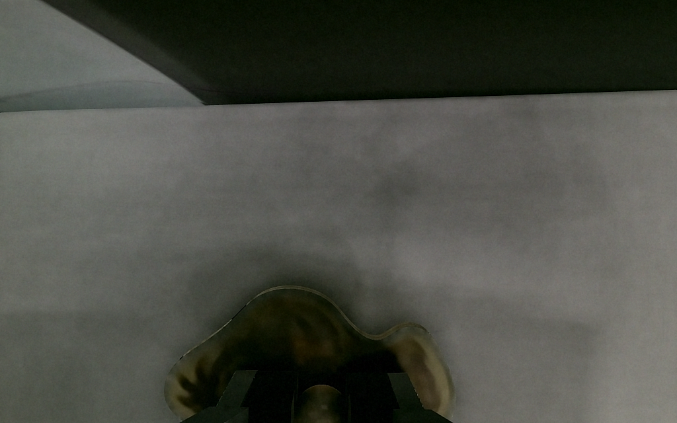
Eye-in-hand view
Camera distance of point (596, 295)? Tell me briefly. Point (596, 295) sits about 115 mm away.
Estimate the true distance between point (646, 252) and point (297, 275). Tell me briefly. Roughly 118 mm.
Please compute the straight-line distance between point (103, 269) and point (637, 149). Tell me briefly. roughly 178 mm
What's the depth of point (637, 149) in this frame? Tell me briefly. The depth is 113 mm.
Point (530, 187) — depth? Tell me briefly. Somewhere near 112 mm.
How far away does point (297, 275) sit from the point where this was shot? Tell me briefly. 110 mm from the camera.
